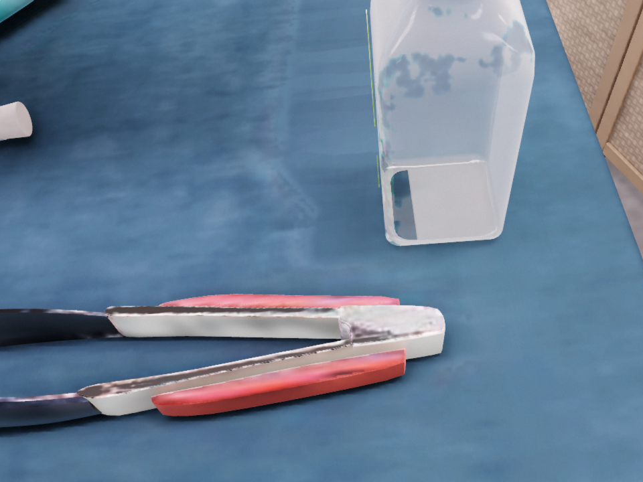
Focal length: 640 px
From the viewpoint of this photo, the spot at (211, 146) is thirty-six centimetres away.
The image puts the spot at (51, 422) at a depth of twenty-eight centimetres.
From the look of it, the clear bottle at (429, 72) is twenty-two centimetres from the camera.
